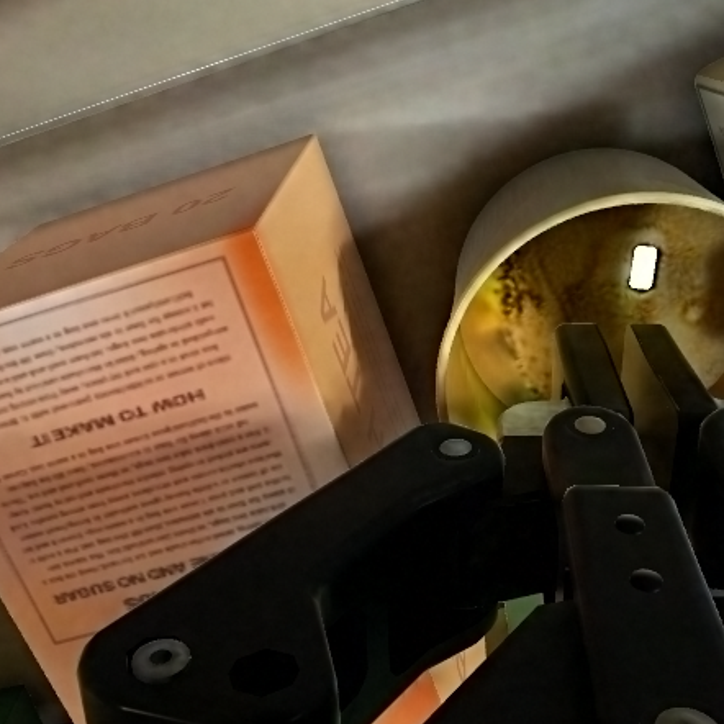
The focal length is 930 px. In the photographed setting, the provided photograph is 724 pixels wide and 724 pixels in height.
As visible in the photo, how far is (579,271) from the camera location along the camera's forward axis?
0.656 ft

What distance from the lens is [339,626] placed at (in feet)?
0.352

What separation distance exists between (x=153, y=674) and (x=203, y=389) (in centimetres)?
7.2

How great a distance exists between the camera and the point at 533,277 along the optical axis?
7.94 inches

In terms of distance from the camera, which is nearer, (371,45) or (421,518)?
(421,518)

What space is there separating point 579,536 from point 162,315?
0.079 m

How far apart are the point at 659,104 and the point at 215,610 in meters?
0.154

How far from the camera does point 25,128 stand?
8.1cm

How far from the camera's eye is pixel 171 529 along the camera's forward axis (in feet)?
0.528

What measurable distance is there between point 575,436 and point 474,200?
0.101m

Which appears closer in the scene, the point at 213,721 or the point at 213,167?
the point at 213,721

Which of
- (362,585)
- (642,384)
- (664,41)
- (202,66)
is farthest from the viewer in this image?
(664,41)

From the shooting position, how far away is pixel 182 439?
6.06 inches

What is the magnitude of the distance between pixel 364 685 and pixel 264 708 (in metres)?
0.030

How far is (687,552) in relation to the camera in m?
0.089

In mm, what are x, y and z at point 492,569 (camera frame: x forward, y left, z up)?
(120, -17, -26)

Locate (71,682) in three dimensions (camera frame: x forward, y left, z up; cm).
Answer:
(17.6, 5.3, -5.9)

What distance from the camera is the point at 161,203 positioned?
18.6cm

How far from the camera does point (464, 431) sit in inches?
4.77

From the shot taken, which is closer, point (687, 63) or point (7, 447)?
point (7, 447)

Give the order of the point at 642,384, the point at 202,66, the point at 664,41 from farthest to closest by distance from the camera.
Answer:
the point at 664,41
the point at 642,384
the point at 202,66

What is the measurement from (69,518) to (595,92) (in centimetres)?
13.5

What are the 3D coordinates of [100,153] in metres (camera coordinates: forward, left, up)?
(0.210, 0.059, 0.047)
